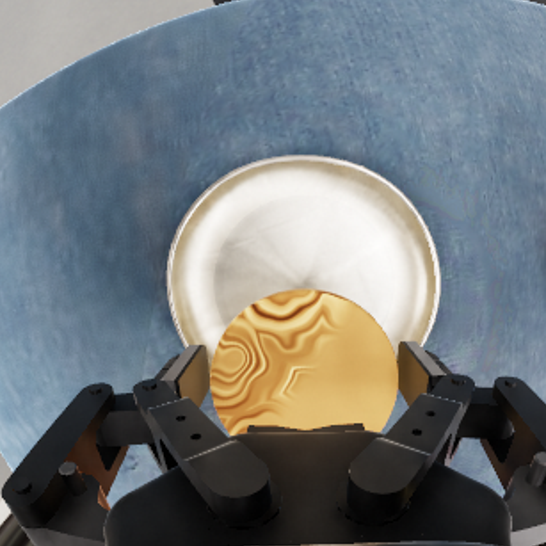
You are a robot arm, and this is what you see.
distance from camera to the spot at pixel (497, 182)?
151 mm.
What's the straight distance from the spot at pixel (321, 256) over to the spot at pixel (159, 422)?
116 mm.
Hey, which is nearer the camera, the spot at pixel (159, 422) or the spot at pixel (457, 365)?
The spot at pixel (159, 422).
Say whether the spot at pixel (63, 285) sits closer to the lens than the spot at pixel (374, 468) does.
No.
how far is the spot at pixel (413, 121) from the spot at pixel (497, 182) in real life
59 mm.
